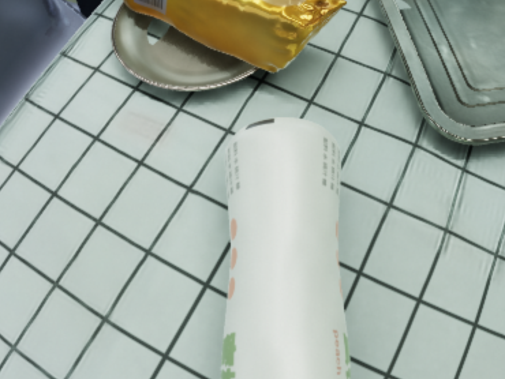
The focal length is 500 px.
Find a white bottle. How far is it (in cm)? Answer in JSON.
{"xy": [275, 311], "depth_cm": 20.2}
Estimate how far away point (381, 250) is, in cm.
27.4
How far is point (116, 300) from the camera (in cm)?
25.9
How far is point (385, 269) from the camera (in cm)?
26.7
